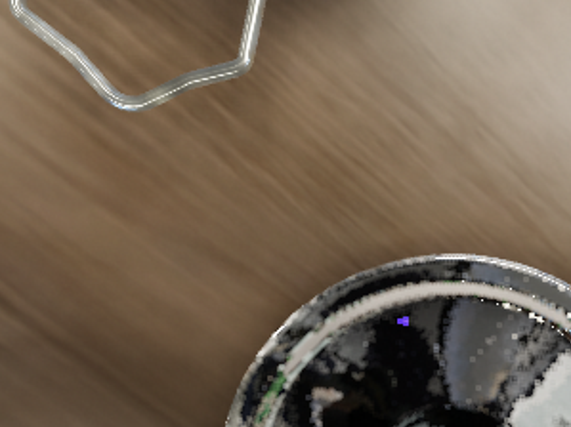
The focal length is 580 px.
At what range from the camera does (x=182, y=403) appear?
0.416 ft

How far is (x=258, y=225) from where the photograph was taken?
121 mm

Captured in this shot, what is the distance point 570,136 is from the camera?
11.2 centimetres

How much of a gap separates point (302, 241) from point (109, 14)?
0.182 ft

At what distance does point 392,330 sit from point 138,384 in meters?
0.06

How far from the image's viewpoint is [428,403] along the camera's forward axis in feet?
0.37

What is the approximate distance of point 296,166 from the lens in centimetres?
11.9

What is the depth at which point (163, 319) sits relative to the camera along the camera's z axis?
4.95 inches

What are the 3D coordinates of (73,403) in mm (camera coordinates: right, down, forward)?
(-44, 41, 130)

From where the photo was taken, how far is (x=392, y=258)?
0.12m

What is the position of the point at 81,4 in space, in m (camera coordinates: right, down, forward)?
(-0.037, -0.038, 0.122)

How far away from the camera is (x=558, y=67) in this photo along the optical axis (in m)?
0.11

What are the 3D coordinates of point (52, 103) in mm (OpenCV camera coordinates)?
(-43, -20, 125)

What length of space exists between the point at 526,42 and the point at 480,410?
0.07 m

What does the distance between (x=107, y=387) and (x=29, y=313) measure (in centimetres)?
2.2

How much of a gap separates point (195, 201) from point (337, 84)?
1.44 inches

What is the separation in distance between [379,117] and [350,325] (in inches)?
1.69

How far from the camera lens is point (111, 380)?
12.8 cm
